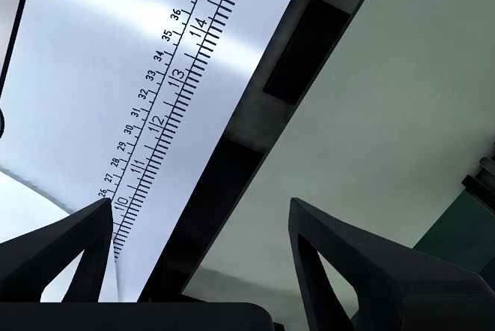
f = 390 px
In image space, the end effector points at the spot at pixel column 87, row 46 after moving up.
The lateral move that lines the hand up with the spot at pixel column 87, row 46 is 5.1 cm left.
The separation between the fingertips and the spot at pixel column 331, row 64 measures 37.9 cm.
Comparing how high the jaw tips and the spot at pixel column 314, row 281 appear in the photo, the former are higher.
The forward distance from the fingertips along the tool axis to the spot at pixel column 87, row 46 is 4.7 cm.
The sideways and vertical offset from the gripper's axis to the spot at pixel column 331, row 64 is 15.9 cm right and 3.0 cm down.
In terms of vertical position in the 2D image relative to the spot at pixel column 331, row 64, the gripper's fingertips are further down.
